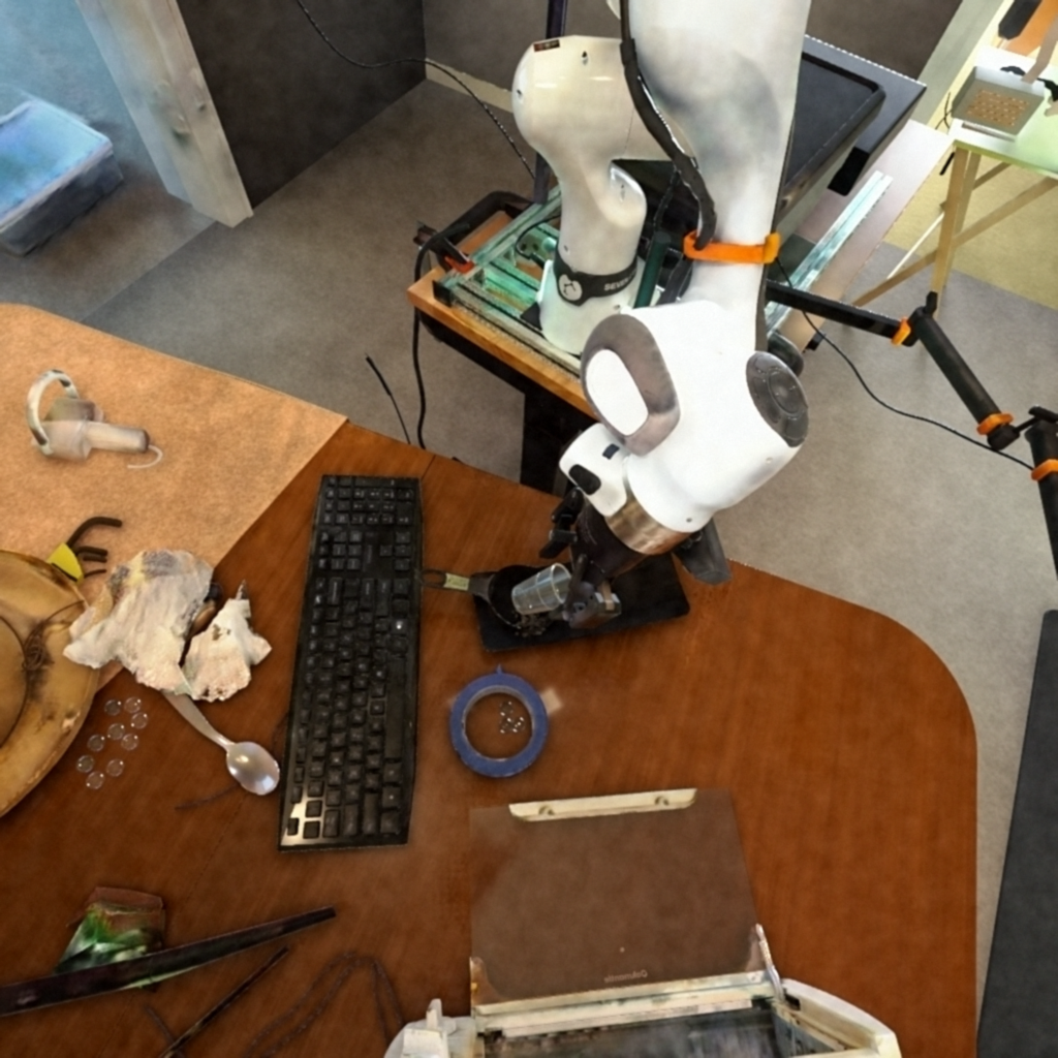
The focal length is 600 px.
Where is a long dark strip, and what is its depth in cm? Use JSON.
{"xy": [200, 953], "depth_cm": 53.5}
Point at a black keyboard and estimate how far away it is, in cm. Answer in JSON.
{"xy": [359, 592], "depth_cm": 72.6}
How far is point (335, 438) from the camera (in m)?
0.848
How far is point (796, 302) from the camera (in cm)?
79.9
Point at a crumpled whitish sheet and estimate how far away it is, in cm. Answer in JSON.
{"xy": [139, 634], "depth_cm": 67.0}
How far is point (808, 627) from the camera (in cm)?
76.2
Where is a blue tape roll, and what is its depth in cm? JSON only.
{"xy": [499, 768], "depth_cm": 63.5}
